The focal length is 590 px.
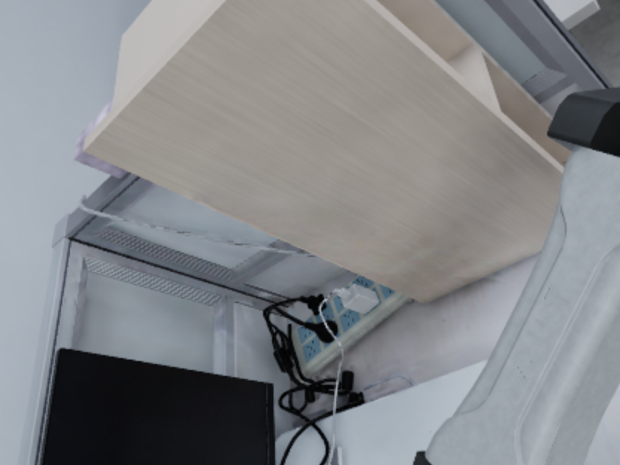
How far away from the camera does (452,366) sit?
0.83 m

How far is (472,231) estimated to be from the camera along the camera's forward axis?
729mm

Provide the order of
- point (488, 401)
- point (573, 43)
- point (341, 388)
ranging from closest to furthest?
point (488, 401)
point (573, 43)
point (341, 388)

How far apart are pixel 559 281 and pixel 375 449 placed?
0.61m

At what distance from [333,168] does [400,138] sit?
0.08m

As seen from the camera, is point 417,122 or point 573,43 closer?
point 417,122

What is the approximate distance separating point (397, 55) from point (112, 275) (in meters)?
0.61

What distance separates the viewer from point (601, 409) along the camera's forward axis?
284 mm

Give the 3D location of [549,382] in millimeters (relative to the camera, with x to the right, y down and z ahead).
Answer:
(111, 69, 266)

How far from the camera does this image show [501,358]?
0.29 metres

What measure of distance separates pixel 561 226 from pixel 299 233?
1.464 ft

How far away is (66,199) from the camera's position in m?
1.28

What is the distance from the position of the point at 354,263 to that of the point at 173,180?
278mm

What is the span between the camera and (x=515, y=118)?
2.319 feet

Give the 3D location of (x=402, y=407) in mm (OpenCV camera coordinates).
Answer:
(128, 242, 807)

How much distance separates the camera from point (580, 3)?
896 millimetres

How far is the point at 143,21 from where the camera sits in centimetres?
55.4

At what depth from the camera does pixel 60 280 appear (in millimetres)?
847

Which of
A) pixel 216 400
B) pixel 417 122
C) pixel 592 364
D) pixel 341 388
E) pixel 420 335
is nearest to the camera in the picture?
pixel 592 364

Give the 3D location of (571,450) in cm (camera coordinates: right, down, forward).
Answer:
(12.7, 10.6, 27.9)

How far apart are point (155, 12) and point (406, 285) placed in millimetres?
496

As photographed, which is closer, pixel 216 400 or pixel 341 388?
pixel 216 400

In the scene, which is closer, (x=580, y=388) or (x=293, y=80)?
(x=580, y=388)
